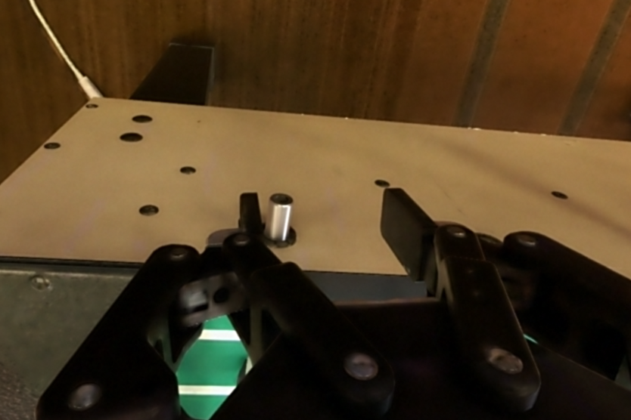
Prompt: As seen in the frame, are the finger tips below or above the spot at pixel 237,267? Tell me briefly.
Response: The finger tips appear above the spot at pixel 237,267 in the frame.

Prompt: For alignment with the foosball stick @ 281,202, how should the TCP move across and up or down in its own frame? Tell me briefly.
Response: You'd move 0.007 meters to the left and 0.032 meters down.

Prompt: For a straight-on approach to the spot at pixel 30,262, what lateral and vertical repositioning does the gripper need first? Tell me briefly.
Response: 0.150 meters to the left and 0.052 meters down, roughly.

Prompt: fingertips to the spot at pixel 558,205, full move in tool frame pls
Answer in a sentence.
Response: You'd move 0.245 meters to the right, 0.076 meters down and 0.152 meters forward.

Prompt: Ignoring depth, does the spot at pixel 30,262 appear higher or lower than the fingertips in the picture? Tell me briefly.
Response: The spot at pixel 30,262 is lower in the picture.

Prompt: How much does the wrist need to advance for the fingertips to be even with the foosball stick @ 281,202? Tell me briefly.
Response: 0.075 meters or so.

